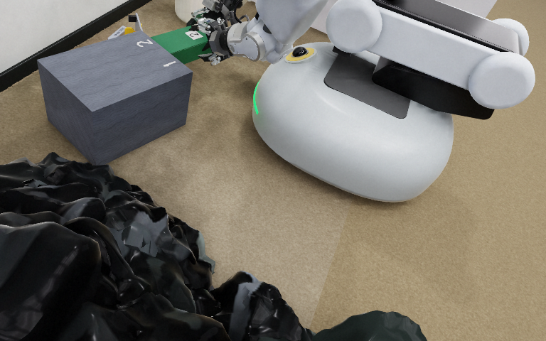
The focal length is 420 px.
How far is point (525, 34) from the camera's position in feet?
3.67

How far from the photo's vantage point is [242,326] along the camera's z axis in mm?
762

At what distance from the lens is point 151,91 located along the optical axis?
1025 mm

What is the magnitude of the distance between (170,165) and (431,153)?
2.292ft

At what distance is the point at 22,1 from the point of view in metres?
1.08

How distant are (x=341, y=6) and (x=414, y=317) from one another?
78.2 centimetres

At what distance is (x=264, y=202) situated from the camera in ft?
3.68

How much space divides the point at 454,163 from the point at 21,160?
1.31 m

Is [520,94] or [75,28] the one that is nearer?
[520,94]

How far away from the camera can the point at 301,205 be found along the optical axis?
45.09 inches

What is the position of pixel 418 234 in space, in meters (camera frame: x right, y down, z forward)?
(0.416, 0.182, 1.187)

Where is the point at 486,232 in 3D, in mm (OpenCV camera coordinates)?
(650, 189, 1263)

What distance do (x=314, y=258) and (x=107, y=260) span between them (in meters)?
0.53

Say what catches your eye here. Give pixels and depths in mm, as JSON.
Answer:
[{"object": "crumpled black bag", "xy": [54, 168], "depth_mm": 925}, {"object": "cabinet", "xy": [88, 98], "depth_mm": 938}]

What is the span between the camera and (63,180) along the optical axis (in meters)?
0.91

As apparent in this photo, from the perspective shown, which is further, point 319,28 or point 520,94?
point 319,28

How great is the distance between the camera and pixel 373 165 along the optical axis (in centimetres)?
107.6
